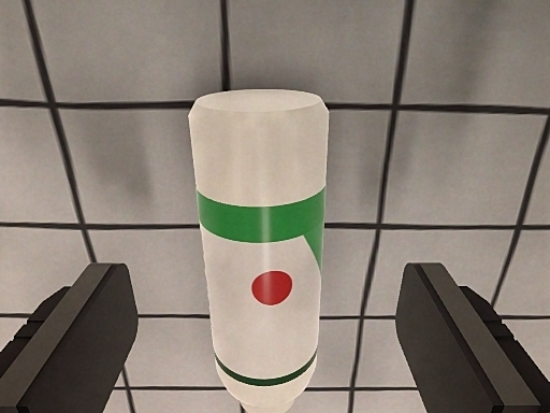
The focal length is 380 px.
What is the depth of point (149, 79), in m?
0.102
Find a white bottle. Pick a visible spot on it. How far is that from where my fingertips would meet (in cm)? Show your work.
Where the fingertips would meet: at (266, 296), depth ~ 9.0 cm
White bottle: at (241, 232), depth ~ 8.5 cm
Forward = object depth - fingertip depth = 8.5 - 9.0 = -0.5 cm
Right of the fingertips ~ -0.6 cm
Down from the fingertips ~ -1.5 cm
Straight-line distance = sqrt(forward**2 + right**2 + down**2) = sqrt((-0.5)**2 + (-0.6)**2 + (-1.5)**2) = 1.7 cm
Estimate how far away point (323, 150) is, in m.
0.086
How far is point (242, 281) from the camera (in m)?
0.091
